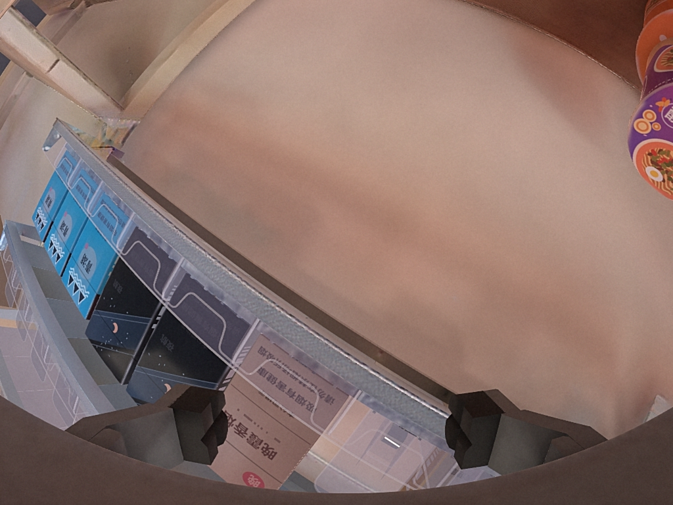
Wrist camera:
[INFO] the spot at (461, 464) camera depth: 6.6 centimetres
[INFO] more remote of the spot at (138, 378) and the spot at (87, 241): the spot at (87, 241)
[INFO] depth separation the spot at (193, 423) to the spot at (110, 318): 10.8 centimetres
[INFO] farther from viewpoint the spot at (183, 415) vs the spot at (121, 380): the spot at (121, 380)
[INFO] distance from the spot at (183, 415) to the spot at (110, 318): 15.9 centimetres
